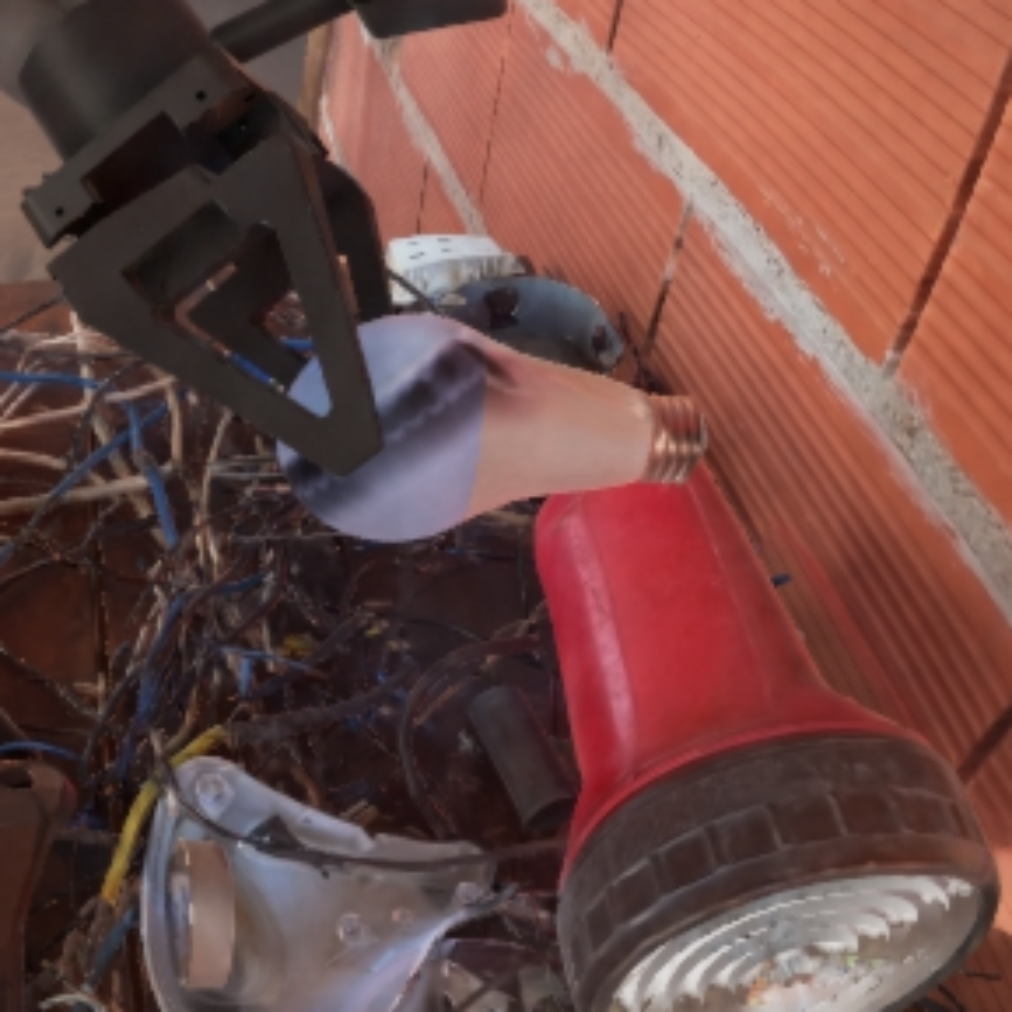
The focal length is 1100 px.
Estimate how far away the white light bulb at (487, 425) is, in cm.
29.0
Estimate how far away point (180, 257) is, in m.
0.26
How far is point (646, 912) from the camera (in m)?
0.24
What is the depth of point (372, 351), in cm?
27.4
